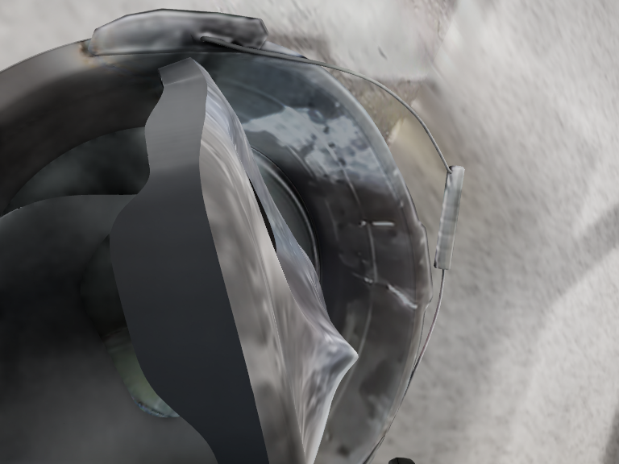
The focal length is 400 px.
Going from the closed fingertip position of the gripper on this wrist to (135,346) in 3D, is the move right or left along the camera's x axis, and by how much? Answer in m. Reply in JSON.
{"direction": "left", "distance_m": 0.025}

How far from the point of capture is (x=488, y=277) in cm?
69.8

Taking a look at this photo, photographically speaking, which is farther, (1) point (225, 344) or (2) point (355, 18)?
(2) point (355, 18)

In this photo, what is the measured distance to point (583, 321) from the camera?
91.3 centimetres

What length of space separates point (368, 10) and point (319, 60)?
0.111 m

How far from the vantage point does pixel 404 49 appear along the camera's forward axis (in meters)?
0.561

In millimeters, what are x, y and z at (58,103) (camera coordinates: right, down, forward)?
(-118, -61, 189)

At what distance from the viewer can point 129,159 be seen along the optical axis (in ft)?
0.872

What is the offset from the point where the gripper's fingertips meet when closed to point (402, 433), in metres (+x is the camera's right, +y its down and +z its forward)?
(0.136, 0.243, 0.503)

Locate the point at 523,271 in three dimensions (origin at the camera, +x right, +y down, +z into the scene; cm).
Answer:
(40.6, 7.4, 76.2)

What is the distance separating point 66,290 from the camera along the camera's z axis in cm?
24.2

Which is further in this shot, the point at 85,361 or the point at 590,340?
the point at 590,340

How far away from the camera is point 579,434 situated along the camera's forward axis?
0.930 m

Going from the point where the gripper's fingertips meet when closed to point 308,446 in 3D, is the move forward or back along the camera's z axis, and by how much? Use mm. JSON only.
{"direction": "forward", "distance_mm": 29}

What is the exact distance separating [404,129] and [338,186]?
0.309 meters

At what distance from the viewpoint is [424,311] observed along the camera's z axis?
0.293 m

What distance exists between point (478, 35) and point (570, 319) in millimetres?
631

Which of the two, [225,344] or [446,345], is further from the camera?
[446,345]

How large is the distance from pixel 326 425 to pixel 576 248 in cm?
82.7

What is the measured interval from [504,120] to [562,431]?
69.2cm

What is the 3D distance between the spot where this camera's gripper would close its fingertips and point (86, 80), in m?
0.184

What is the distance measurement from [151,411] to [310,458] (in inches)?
7.64

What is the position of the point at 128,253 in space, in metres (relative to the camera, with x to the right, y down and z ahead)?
(-0.025, 0.003, 0.055)

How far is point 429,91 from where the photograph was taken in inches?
23.42

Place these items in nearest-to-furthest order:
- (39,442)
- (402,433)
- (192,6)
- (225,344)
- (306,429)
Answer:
(225,344) → (306,429) → (39,442) → (192,6) → (402,433)

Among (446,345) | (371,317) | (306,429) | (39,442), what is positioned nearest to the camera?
(306,429)

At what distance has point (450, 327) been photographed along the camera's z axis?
2.123ft
